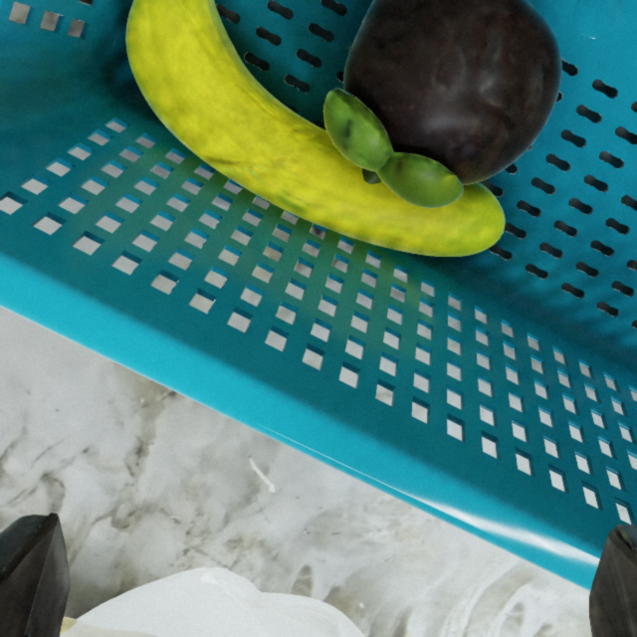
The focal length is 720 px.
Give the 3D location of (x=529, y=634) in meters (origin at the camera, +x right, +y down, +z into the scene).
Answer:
(0.094, 0.141, 0.319)

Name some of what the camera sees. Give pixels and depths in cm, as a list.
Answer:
- turquoise plastic basket (102, 310): 16.4 cm
- dark purple mangosteen (479, 83): 18.8 cm

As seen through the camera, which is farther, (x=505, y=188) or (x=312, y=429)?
(x=505, y=188)

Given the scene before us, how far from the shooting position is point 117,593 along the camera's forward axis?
0.324 metres

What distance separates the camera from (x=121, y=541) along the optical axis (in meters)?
0.315

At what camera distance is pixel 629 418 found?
23.8 centimetres

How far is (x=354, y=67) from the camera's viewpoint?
0.661ft

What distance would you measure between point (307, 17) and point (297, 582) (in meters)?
0.231

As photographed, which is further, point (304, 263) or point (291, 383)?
point (304, 263)

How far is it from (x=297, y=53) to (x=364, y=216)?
65 millimetres

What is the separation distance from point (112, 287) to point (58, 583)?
81 millimetres

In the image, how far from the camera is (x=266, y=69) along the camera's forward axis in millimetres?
246

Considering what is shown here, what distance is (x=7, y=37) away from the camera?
0.652 ft

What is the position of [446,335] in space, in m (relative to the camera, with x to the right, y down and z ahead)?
(0.040, 0.005, 0.226)

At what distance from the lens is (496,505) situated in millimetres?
174

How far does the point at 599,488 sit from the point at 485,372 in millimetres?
46

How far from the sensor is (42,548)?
0.303 feet

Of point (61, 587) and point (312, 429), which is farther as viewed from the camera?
point (312, 429)
